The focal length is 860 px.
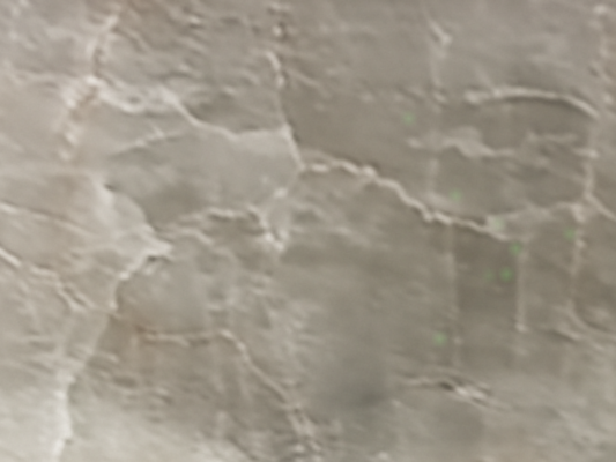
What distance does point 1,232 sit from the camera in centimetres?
12.5

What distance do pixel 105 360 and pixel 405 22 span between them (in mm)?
66

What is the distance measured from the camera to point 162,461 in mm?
127

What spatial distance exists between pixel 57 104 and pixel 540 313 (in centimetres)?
7.6

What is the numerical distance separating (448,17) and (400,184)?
2.4 centimetres

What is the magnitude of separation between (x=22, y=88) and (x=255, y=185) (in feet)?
0.120

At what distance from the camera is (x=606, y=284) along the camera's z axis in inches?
4.83

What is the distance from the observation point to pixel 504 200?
12.2 cm

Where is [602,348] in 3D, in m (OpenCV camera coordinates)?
(0.042, 0.017, 0.124)

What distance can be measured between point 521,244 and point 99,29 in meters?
0.068

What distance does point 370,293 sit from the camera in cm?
12.4

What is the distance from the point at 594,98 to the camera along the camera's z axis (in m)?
0.120

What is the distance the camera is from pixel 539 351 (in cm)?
12.4

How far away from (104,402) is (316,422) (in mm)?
32

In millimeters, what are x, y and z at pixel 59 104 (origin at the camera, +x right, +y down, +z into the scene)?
(-36, -18, 123)

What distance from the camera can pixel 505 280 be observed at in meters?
0.123

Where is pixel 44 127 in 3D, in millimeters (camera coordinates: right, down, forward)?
(-38, -15, 124)

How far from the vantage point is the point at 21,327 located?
12.6 cm
